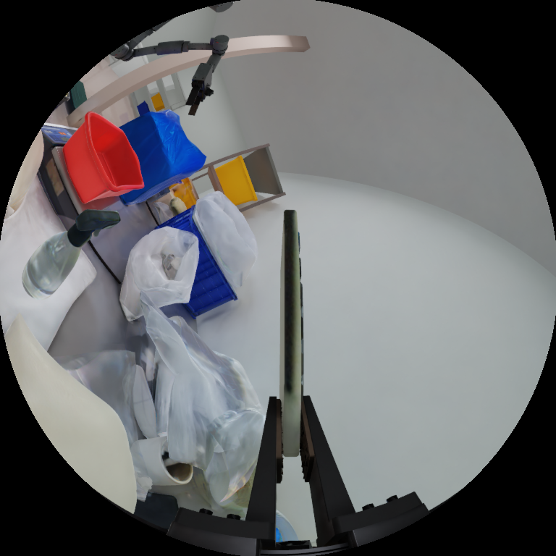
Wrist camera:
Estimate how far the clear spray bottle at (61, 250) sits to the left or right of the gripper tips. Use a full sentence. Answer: Laterally, the clear spray bottle at (61, 250) lies away from the gripper tips by 29.3 cm to the left.
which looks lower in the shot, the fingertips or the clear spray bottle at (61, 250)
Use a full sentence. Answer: The fingertips are lower in the shot.
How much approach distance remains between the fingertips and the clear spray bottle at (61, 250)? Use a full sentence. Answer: The along-axis distance from the fingertips to the clear spray bottle at (61, 250) works out to 4.1 cm.
